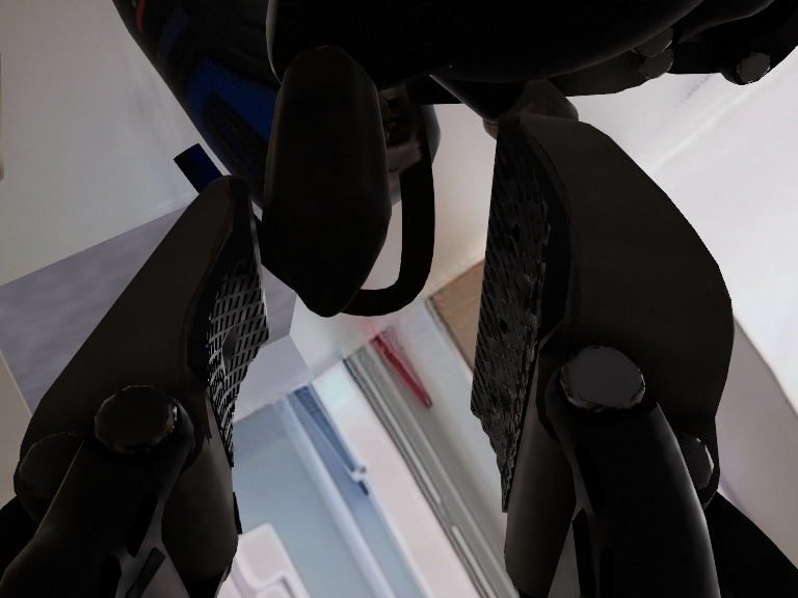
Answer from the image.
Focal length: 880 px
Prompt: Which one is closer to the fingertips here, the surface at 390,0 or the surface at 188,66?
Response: the surface at 390,0

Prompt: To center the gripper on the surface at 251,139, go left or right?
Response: left

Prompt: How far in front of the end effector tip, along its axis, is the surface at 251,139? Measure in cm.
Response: 13.9 centimetres

